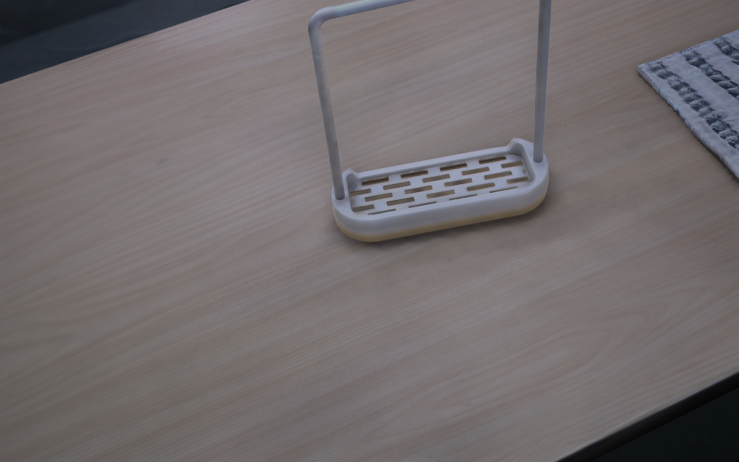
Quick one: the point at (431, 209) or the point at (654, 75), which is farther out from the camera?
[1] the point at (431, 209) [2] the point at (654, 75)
[2] the point at (654, 75)

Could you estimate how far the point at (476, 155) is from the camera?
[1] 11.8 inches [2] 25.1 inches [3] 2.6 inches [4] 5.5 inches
[2] 25.1 inches

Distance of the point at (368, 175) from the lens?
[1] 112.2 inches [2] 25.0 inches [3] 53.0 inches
[2] 25.0 inches

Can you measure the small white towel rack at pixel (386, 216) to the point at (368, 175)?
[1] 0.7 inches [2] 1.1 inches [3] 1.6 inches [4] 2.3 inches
[4] 2.3 inches

